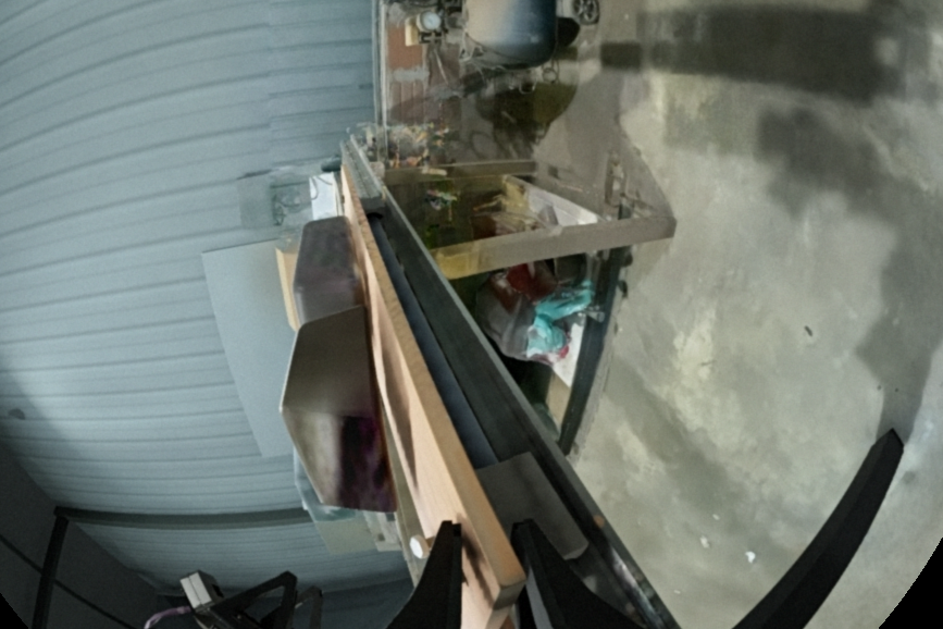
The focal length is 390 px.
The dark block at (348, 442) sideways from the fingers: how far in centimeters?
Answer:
Something like 5.2 cm left.
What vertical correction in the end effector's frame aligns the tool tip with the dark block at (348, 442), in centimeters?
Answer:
Shift 1.1 cm down.
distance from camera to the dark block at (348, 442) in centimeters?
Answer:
It's about 14.2 cm away.
